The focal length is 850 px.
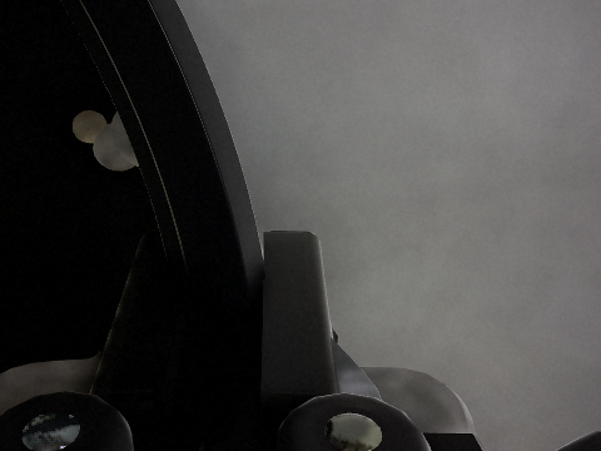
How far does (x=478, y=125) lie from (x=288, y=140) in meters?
0.03

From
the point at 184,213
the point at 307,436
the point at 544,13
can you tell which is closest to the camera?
the point at 307,436

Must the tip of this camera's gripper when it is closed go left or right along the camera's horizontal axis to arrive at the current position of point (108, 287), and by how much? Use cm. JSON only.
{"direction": "left", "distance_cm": 2.7}

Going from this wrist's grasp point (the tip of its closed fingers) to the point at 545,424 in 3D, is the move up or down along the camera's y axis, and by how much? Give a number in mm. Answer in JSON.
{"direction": "down", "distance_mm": 26}

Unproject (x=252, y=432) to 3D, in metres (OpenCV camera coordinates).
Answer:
(-0.005, 0.023, 0.095)

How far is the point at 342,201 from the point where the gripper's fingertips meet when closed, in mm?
43

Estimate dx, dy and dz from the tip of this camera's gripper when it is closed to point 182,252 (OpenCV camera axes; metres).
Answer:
(-0.003, -0.007, -0.021)

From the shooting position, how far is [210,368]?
0.306ft

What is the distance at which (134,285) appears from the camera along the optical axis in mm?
91

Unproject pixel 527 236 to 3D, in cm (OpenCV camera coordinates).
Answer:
(3.7, 0.2, 14.0)

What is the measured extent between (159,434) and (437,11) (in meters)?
0.08

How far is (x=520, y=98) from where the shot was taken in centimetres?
13.1

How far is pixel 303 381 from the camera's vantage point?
7.6cm

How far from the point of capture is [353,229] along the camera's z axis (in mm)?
149

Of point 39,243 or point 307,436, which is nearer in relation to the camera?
point 307,436

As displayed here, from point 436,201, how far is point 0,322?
0.303 feet

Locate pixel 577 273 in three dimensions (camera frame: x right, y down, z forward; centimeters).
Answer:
(4.5, 0.8, 14.0)

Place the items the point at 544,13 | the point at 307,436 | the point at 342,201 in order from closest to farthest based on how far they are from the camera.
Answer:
the point at 307,436
the point at 544,13
the point at 342,201

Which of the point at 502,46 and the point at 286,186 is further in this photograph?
the point at 286,186

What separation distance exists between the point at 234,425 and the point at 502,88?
69mm

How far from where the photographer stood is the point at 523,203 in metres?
0.14

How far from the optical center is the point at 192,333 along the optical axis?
9.5 cm

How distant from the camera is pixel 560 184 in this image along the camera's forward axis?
135mm

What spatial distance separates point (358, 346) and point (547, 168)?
0.160ft

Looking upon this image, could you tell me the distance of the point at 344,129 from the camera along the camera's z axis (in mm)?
142
